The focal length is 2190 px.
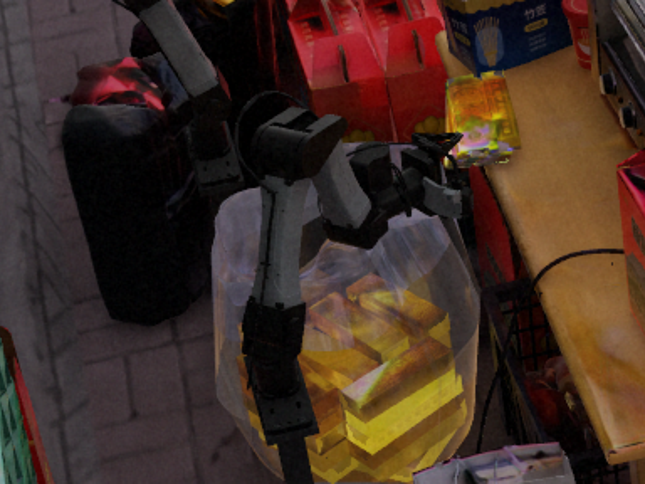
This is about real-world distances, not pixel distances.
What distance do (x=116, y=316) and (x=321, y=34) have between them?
0.673 metres

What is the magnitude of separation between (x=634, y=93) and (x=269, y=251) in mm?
654

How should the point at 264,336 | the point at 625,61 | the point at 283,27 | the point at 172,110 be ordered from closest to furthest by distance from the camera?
the point at 264,336
the point at 625,61
the point at 172,110
the point at 283,27

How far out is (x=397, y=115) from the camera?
4.094m

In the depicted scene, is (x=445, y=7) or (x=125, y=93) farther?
(x=125, y=93)

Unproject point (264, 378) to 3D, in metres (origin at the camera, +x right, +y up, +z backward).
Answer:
(-0.086, -0.203, -3.252)

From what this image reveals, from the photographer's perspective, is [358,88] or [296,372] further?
[358,88]

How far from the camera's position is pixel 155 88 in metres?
4.114

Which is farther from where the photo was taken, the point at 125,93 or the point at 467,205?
the point at 125,93

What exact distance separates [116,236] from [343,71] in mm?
525

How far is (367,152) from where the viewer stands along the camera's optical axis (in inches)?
133.15

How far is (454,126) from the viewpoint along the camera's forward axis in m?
3.588

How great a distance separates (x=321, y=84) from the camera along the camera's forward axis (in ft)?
13.265

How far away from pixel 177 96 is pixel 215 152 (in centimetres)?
26.0

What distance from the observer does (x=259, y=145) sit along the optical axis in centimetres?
317.1

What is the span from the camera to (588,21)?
11.764ft

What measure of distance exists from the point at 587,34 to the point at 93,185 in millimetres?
979

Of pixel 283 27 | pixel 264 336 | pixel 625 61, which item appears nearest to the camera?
pixel 264 336

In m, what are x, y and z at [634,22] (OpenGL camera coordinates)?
(0.492, 0.346, -3.447)

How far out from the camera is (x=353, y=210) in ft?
10.886

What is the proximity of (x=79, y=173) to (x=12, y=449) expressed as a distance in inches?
48.43

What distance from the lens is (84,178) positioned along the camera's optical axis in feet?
13.246

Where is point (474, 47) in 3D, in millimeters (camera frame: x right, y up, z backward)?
(258, 329, -3707)
